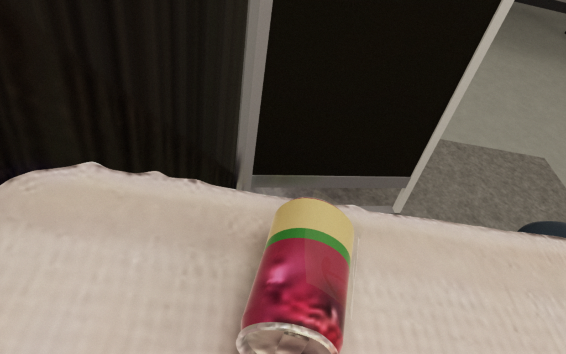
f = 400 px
Q: Give the depth of the red can @ (288,295) relative to the camera. Answer in inches.
A: 7.4
Q: Give the depth of the surface at (101,272) relative to the camera. Answer in inches.
A: 9.2
Q: Give the depth of the surface at (273,353) relative to the camera. Answer in inches.
A: 8.0
